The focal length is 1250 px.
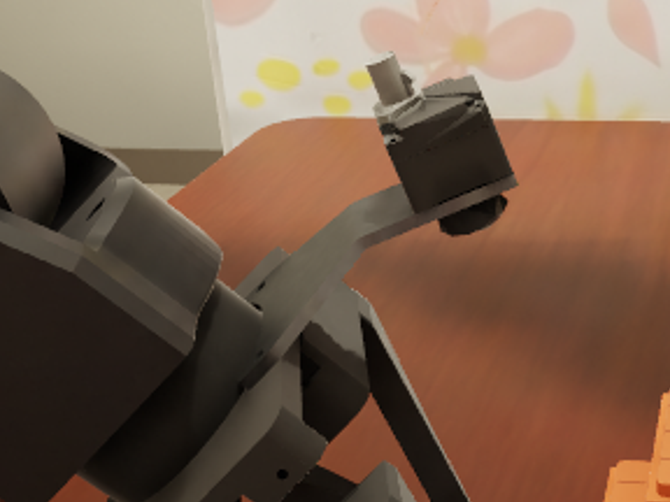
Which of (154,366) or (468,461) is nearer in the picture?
(154,366)

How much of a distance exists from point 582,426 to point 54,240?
0.30 m

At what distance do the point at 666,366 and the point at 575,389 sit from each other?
0.148ft

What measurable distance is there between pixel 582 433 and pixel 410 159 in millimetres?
254

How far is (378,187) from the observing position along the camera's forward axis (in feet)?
2.63

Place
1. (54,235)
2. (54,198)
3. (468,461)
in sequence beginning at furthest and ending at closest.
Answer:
(468,461) → (54,198) → (54,235)

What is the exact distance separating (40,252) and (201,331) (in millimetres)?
46

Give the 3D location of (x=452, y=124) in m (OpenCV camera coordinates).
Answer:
(0.026, -0.029, 0.280)

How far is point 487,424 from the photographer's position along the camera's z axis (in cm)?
51.9

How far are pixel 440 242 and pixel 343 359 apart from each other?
1.299 feet

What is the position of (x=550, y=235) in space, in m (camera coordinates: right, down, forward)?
(0.121, -0.008, 0.699)

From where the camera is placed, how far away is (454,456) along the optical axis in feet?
1.64

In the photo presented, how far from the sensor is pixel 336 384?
0.994ft

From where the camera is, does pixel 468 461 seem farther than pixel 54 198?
Yes

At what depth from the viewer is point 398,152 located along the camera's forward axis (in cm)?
28.2

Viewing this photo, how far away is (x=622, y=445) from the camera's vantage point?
492 mm

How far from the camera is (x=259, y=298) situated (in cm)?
32.2

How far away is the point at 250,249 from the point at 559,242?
17.7 centimetres

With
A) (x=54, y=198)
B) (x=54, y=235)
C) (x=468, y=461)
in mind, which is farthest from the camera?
(x=468, y=461)

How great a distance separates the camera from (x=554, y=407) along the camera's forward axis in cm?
52.4

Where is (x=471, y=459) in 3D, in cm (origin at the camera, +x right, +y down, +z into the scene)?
(5.4, 8.3, 49.6)

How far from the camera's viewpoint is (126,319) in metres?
0.27

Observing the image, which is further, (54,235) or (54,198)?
(54,198)
